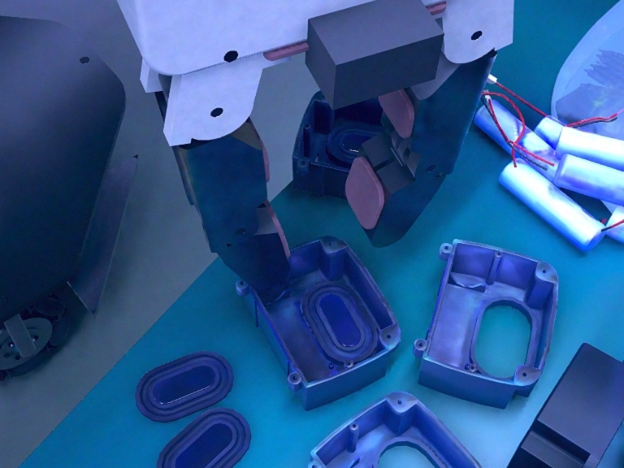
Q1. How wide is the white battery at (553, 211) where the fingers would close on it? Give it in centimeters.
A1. 1.9 centimetres

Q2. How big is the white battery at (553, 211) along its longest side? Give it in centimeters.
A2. 6.8 centimetres

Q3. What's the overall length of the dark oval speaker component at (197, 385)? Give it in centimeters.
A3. 5.1 centimetres

